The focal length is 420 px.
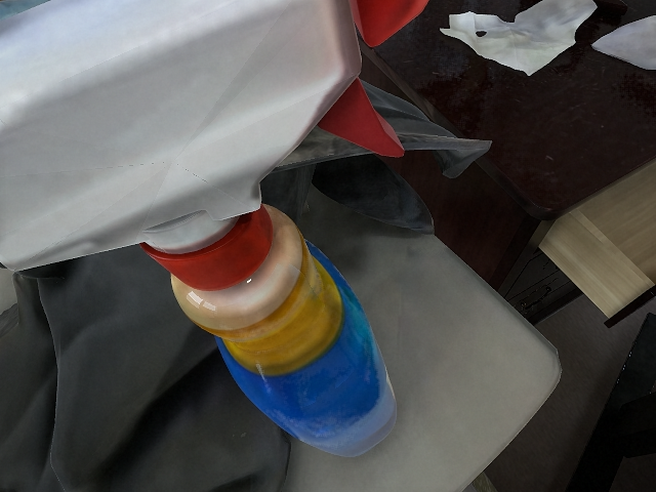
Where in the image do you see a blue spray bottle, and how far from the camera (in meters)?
(338,367), 0.157 meters

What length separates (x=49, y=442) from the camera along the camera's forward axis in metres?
0.237

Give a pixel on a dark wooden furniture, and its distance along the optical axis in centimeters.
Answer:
(537, 291), 79.1 centimeters

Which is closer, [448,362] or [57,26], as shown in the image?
[57,26]

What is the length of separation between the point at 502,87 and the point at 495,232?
0.592 feet

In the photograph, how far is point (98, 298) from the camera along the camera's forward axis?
0.222m

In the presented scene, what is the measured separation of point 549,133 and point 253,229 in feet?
1.556

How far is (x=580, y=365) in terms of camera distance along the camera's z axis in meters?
1.098

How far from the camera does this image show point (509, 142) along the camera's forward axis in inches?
18.71

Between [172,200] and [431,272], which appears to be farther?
[431,272]

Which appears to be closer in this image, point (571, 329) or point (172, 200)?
point (172, 200)

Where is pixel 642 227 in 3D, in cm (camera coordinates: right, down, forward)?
(41.5, -2.5, 55.7)

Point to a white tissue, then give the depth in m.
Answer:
(537,39), 0.562 m

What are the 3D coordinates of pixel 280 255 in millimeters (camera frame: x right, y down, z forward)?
(-14, 3, 122)

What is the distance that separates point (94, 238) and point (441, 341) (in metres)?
0.257

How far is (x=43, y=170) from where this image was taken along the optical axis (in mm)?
69

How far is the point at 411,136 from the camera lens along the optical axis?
0.597ft

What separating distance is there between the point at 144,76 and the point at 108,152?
1.6 centimetres

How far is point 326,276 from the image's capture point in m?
0.167

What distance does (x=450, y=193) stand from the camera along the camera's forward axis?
61.0cm
